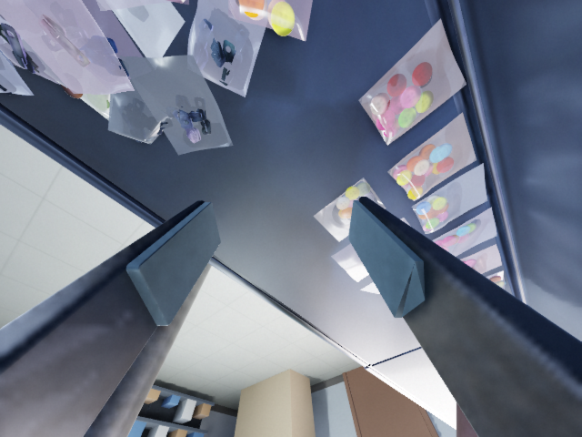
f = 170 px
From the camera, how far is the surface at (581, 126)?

10.8 cm

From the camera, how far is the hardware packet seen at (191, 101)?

13.3 cm

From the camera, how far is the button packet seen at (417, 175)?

16.7 cm

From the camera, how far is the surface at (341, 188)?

18.3 cm

